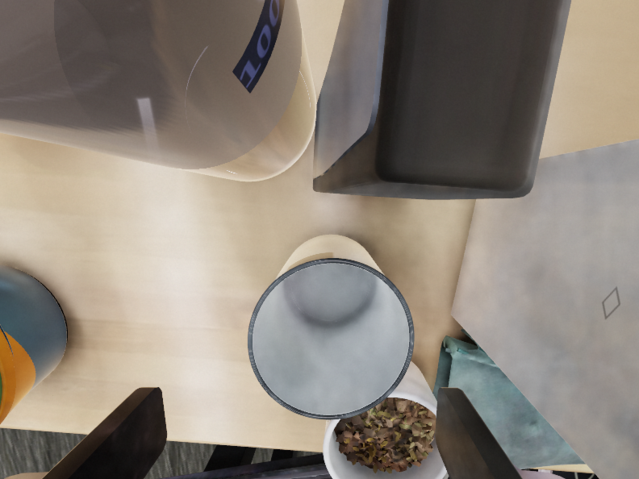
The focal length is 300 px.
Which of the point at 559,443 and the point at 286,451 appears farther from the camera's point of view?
the point at 286,451

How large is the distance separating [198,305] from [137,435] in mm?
151

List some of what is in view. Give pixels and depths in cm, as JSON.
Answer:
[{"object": "white mug", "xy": [302, 336], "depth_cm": 19.3}, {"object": "orange bowl", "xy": [22, 366], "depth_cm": 19.2}]

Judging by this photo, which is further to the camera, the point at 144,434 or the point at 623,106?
the point at 623,106

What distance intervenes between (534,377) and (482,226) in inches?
3.82

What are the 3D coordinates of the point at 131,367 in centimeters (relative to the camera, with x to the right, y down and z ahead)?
(-14.8, 10.2, 23.7)

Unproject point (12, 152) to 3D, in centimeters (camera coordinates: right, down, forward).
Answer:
(-20.9, -5.8, 21.9)

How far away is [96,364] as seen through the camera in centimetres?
23.8

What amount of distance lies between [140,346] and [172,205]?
0.114m

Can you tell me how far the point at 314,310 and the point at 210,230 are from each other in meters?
0.095

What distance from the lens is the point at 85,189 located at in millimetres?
219

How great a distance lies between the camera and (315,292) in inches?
8.49

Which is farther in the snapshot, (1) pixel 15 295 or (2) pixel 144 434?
(1) pixel 15 295

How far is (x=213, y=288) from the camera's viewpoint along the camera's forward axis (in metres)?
0.224

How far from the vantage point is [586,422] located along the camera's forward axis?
91 mm

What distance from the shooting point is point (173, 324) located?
0.753 feet

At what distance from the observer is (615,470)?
0.080 metres

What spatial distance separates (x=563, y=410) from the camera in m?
0.101
